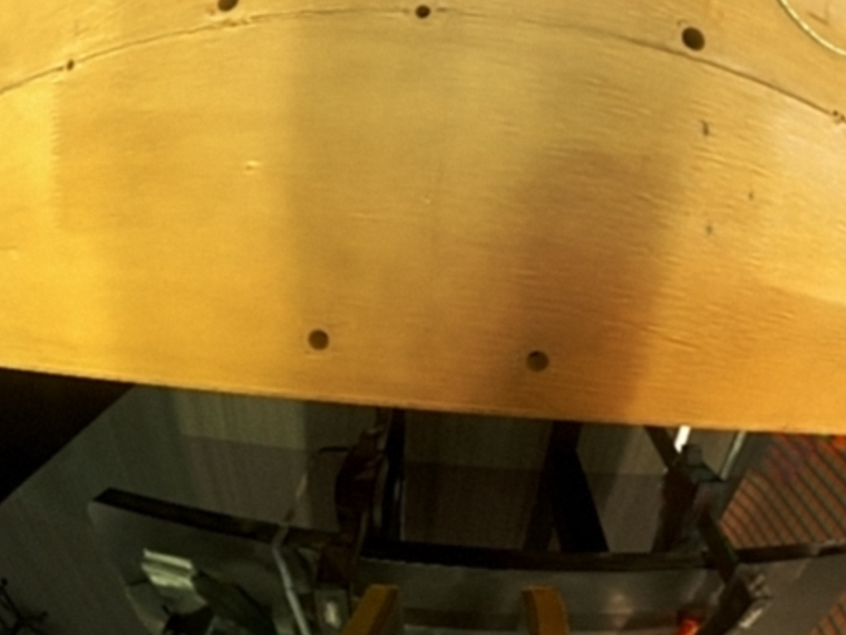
Side of the surface at 593,307 with respect to the end effector: left or right?

right

How far in front of the end effector tip, along its axis, is the surface at 813,254, in cm?

roughly 6.1 centimetres

Would the hand remain short of the surface at 593,307 following a 16 centimetres forward move along its axis? True or false?

false

